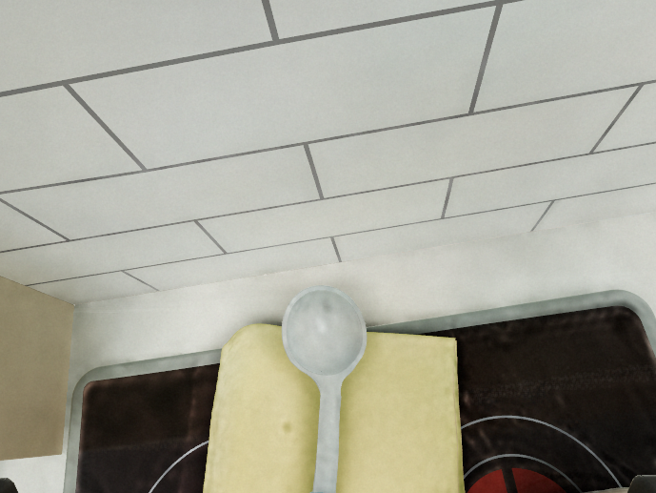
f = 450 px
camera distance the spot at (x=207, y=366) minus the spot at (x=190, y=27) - 13 cm
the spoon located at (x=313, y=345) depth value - 21 cm
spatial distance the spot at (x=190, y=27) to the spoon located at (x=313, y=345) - 15 cm
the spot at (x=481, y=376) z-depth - 20 cm
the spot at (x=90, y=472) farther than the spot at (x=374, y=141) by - 7 cm
